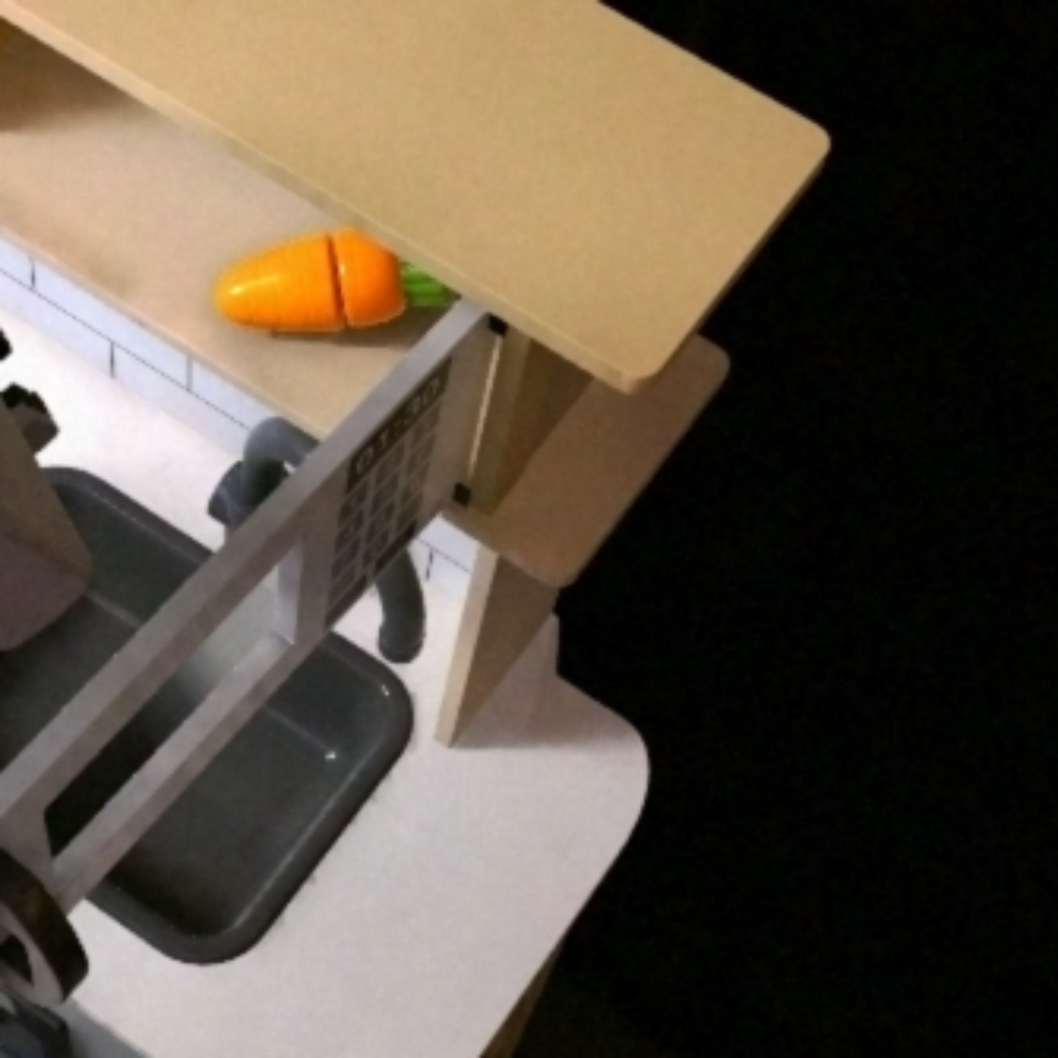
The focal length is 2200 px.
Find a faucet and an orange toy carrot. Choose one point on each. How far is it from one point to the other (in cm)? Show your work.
Faucet: at (405, 601), depth ≈ 96.7 cm
Orange toy carrot: at (266, 279), depth ≈ 81.6 cm
Difference in the image plane ≈ 13.0 cm
Depth difference = 96.7 - 81.6 = 15.1 cm
Total distance = √(difference in the image plane² + depth difference²) = √(13.0² + 15.1²) = 19.9 cm
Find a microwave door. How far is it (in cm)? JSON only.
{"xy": [140, 727], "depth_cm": 70.3}
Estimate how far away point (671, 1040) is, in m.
1.562
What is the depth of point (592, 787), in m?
1.050
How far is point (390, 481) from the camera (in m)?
0.728
